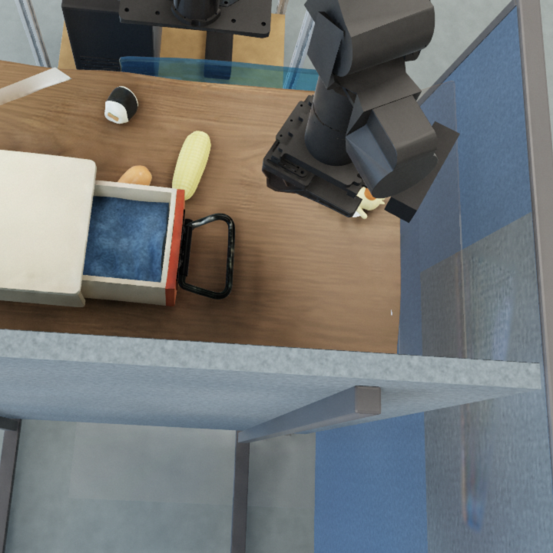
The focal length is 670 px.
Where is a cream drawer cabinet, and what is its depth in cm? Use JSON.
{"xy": [33, 255], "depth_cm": 69.8}
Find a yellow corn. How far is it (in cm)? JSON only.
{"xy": [188, 163], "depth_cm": 81.5}
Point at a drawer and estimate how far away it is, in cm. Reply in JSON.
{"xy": [173, 266], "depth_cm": 72.4}
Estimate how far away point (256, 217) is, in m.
0.840
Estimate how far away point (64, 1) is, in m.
1.178
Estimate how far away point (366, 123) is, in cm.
51.6
